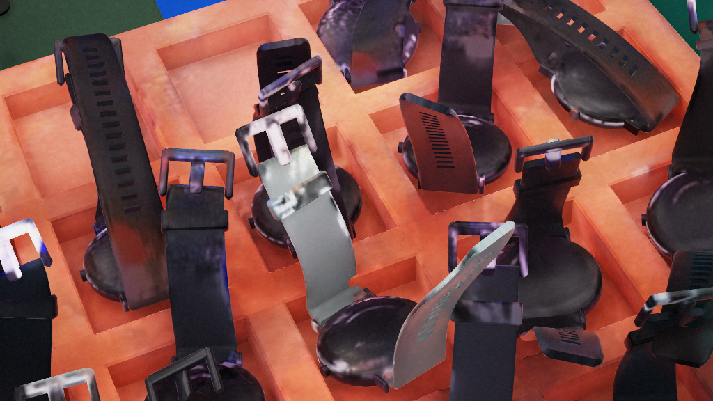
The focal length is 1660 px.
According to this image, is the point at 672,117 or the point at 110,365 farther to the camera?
the point at 672,117

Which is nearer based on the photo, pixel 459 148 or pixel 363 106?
pixel 459 148

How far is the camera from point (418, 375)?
592 millimetres

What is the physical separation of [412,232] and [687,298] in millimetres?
141

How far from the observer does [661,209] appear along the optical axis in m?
0.647

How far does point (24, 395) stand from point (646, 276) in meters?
0.234

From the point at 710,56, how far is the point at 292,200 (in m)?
0.171

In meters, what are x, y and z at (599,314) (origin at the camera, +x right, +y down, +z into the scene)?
(0.092, 0.043, 0.632)

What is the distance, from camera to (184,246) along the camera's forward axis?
0.607 m

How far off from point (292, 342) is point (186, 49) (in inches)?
7.07

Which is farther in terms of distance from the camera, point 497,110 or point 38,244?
point 497,110

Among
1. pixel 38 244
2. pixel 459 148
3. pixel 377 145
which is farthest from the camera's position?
pixel 377 145

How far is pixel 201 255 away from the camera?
607mm

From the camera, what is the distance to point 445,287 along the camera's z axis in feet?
1.688

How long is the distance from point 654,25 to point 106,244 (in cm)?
25.6

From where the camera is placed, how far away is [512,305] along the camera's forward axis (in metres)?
0.571

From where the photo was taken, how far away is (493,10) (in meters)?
0.681

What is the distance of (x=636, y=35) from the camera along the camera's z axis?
71.8cm

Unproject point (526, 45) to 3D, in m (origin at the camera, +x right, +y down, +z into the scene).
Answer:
(0.073, -0.067, 0.717)

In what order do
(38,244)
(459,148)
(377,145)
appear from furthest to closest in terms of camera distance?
(377,145), (459,148), (38,244)

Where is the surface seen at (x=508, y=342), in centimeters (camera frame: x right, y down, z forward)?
(5.3, 4.9, 57.3)

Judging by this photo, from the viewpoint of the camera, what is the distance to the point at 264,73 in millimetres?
623

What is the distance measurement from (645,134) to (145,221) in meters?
0.216
